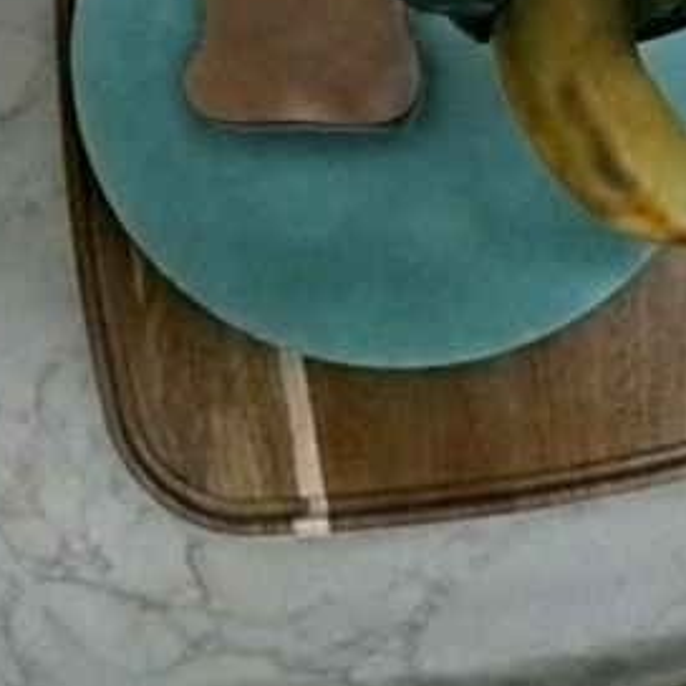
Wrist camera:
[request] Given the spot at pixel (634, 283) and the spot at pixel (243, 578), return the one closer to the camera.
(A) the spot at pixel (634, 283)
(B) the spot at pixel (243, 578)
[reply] (A)
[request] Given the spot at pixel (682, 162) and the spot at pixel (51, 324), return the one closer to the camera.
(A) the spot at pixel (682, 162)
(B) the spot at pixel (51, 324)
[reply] (A)
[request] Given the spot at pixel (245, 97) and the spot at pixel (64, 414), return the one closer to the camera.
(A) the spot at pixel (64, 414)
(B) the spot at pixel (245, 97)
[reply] (B)
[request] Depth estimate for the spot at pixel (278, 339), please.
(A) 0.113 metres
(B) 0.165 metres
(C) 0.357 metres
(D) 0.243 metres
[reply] (D)
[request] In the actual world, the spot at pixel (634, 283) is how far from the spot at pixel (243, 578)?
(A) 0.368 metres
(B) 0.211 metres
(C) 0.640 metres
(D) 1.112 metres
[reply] (B)
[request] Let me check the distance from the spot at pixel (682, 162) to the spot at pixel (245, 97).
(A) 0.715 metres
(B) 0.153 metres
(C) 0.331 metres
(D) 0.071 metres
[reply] (B)
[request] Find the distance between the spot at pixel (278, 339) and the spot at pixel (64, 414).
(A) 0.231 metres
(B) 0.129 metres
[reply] (B)
